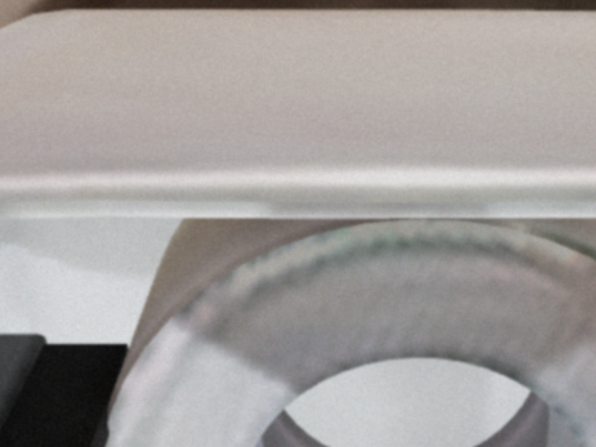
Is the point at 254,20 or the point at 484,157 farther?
the point at 254,20

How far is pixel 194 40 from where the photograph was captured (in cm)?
11.6

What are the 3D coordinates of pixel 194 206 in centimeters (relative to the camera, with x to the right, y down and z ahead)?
(-0.6, -0.1, 6.6)

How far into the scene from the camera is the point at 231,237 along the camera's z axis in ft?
0.302

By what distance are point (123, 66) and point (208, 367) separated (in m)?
0.031

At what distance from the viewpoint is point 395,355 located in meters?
0.089

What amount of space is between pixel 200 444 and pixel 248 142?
0.096 ft

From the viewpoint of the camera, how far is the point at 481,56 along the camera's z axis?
0.107m

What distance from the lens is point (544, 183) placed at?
0.066 metres

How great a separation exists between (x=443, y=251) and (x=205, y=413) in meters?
0.024

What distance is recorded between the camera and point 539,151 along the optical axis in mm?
73

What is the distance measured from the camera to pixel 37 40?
118 millimetres

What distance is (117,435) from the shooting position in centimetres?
9.3

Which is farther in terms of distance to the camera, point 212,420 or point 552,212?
point 212,420

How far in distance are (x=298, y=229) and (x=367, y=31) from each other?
0.042 metres

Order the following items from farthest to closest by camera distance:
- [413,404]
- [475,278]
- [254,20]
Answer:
[413,404], [254,20], [475,278]

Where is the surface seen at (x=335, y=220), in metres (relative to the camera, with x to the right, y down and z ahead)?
(0.003, 0.000, 0.085)

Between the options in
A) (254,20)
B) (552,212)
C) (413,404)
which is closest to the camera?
(552,212)

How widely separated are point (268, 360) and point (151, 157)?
23mm

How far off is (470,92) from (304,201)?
0.031 meters

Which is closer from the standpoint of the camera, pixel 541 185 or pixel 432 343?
pixel 541 185

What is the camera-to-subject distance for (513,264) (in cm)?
8.5

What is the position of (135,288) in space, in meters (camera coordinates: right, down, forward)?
(-0.022, 0.009, 0.153)
